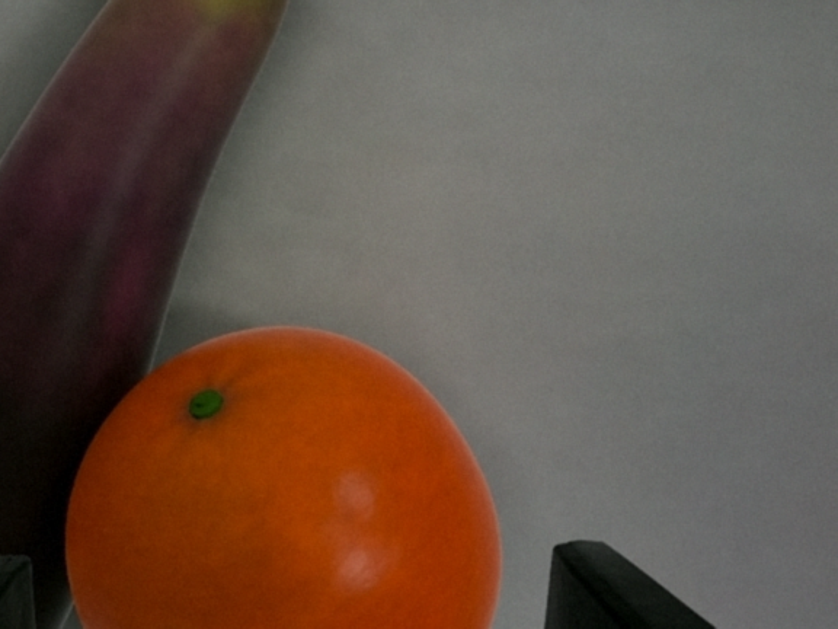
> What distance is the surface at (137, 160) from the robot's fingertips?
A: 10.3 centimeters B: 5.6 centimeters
A
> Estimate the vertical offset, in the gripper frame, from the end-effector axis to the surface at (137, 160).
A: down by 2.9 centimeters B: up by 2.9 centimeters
B
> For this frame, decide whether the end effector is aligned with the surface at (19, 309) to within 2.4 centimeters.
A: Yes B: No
B
